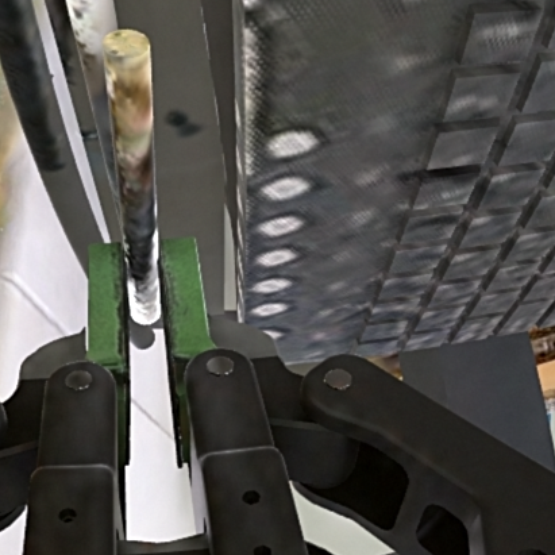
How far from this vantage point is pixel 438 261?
0.200 m

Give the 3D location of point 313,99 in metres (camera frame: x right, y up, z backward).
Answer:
(0.007, 0.034, -0.133)

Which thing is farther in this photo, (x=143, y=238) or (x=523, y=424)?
(x=523, y=424)

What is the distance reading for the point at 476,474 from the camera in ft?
0.332

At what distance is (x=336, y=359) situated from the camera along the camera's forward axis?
0.121 metres

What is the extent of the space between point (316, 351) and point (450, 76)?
5.50 inches

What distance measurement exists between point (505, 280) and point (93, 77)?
14.5 centimetres

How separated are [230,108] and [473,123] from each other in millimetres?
58

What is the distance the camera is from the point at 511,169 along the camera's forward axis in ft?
0.544

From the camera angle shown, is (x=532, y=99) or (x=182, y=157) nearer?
(x=532, y=99)

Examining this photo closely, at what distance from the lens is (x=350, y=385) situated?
116mm

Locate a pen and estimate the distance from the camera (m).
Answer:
[143, 247], 0.139 m

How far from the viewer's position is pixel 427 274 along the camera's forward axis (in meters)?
0.207

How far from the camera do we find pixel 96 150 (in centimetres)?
17.7

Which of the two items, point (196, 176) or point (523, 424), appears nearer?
point (196, 176)

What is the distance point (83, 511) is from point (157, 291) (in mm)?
75

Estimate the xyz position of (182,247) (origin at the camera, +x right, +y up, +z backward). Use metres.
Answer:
(-0.020, 0.006, -0.150)

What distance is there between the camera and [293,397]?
12.1cm
